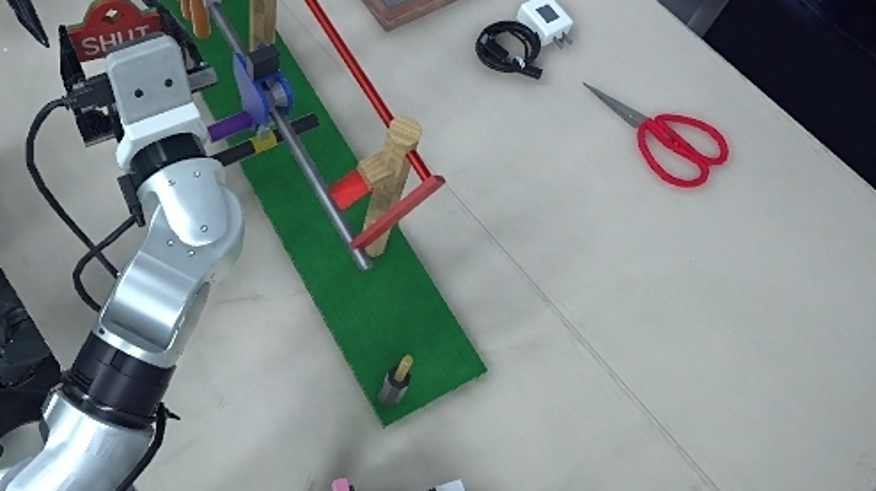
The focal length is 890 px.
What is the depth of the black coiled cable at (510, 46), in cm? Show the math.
Physical size: about 6.7 cm
Opposite edges: (477, 40), (538, 52)
Size in the image = sqrt((538 - 477)^2 + (52 - 40)^2) = 62 px
Distance from the camera = focal length * physical size / size in the image = 890 * 6.7 / 62 = 96.2 cm
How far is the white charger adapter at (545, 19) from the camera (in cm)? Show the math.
Physical size: about 6.6 cm
Opposite edges: (528, 1), (570, 45)
Size in the image = sqrt((570 - 528)^2 + (45 - 1)^2) = 61 px
Distance from the camera = focal length * physical size / size in the image = 890 * 6.6 / 61 = 96.3 cm
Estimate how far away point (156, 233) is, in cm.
56.5
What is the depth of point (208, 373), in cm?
78.0
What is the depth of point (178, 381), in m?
0.775
